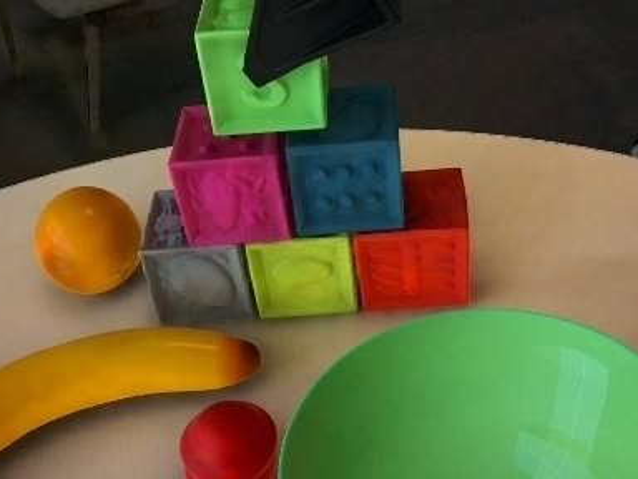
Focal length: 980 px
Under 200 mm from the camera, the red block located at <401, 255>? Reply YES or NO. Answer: NO
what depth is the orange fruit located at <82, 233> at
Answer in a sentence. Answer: Looking through the camera, the orange fruit located at <82, 233> is about 537 mm away.
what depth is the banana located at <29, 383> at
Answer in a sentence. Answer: From where the picture was taken, the banana located at <29, 383> is about 472 mm away.
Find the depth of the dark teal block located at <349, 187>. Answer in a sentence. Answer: Relative to the camera, the dark teal block located at <349, 187> sits at a depth of 488 mm.
